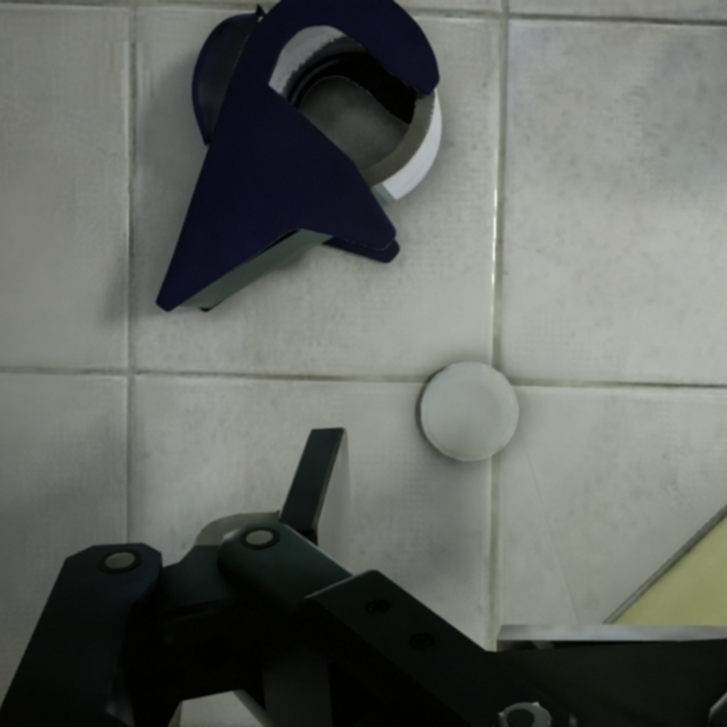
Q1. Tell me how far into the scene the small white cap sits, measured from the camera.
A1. 33.3 cm.

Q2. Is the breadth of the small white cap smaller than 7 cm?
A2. Yes.

